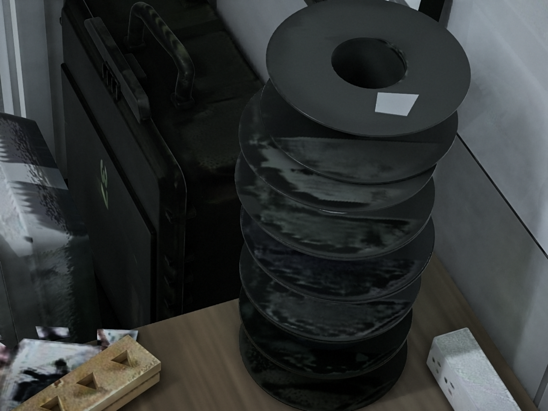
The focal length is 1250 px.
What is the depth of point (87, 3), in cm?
211.0
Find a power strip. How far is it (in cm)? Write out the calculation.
Location: (460, 367)
Edge pixels: (445, 395), (491, 364)
Apparent size = sqrt((491 - 445)**2 + (395 - 364)**2) = 55 px
Physical size ~ 6.7 cm
Depth = focal length * physical size / apparent size = 1250 * 6.7 / 55 = 152.3 cm
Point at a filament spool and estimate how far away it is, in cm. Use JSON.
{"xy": [343, 286], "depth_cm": 128.2}
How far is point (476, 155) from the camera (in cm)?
143.8
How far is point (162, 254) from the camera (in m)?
1.972
